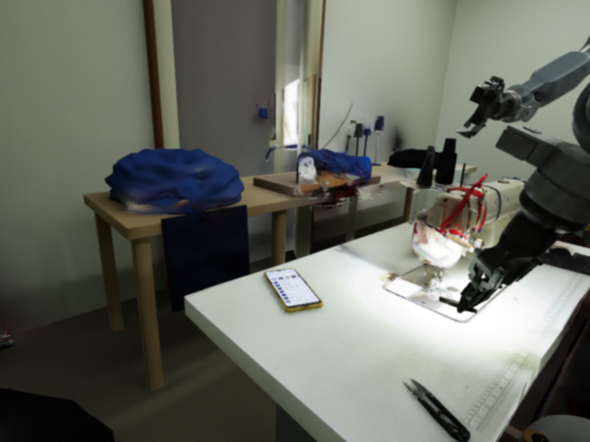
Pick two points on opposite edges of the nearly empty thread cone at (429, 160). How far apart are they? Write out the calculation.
Physical span ≈ 12.8 cm
Edge pixels: (423, 187), (433, 145)
Apparent span = √((433 - 423)² + (187 - 145)²) = 43 px
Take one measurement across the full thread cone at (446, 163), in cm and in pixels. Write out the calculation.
Physical span ≈ 14.6 cm
Edge pixels: (443, 184), (451, 138)
Apparent span = √((451 - 443)² + (184 - 138)²) = 47 px
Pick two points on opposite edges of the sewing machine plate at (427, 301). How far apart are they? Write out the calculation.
Physical span ≈ 6.1 cm
Edge pixels: (413, 294), (441, 306)
Apparent span = √((441 - 413)² + (306 - 294)²) = 30 px
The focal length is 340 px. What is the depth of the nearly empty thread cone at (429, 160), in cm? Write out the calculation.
Distance from the camera = focal length × physical span / apparent span = 340 × 12.8 / 43 = 101.2 cm
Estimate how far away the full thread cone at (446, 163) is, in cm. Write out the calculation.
Distance from the camera = focal length × physical span / apparent span = 340 × 14.6 / 47 = 105.6 cm
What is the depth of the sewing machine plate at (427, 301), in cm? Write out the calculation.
Distance from the camera = focal length × physical span / apparent span = 340 × 6.1 / 30 = 69.1 cm
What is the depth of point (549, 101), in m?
0.972
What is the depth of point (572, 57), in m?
0.937
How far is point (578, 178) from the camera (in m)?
0.323
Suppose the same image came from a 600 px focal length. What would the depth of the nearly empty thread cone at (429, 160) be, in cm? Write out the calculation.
Distance from the camera = focal length × physical span / apparent span = 600 × 12.8 / 43 = 178.6 cm
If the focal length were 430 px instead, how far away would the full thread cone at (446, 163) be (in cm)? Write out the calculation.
Distance from the camera = focal length × physical span / apparent span = 430 × 14.6 / 47 = 133.6 cm
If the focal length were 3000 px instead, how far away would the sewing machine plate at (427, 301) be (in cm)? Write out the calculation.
Distance from the camera = focal length × physical span / apparent span = 3000 × 6.1 / 30 = 610.0 cm
